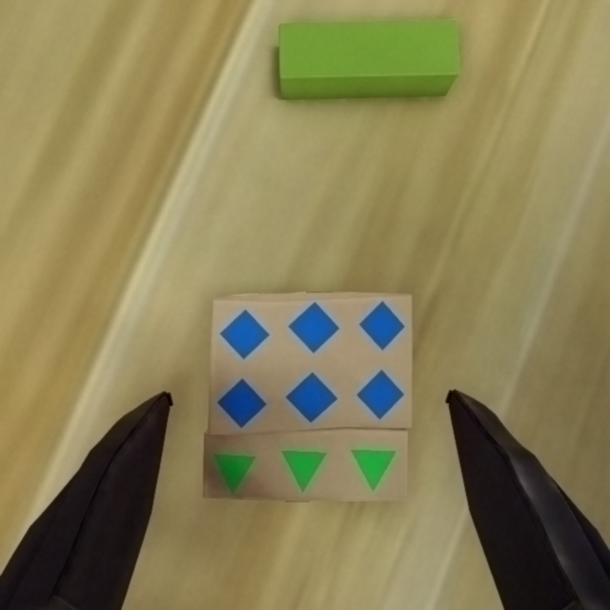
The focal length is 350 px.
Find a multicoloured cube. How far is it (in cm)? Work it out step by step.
Position in the image: (331, 398)
Opposite edges: (307, 291), (307, 502)
Size in the image = 502 − 291 = 211 px
Physical size ≈ 5.5 cm
Depth = focal length × physical size ÷ size in the image = 350 × 5.5 ÷ 211 = 9.1 cm
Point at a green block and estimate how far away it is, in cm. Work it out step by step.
Position in the image: (326, 69)
Opposite edges: (279, 61), (459, 57)
Size in the image = √((459 − 279)² + (61 − 57)²) = 180 px
Physical size ≈ 7.3 cm
Depth = focal length × physical size ÷ size in the image = 350 × 7.3 ÷ 180 = 14.2 cm
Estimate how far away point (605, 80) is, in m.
0.156
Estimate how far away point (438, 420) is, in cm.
14.8
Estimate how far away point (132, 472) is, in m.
0.079
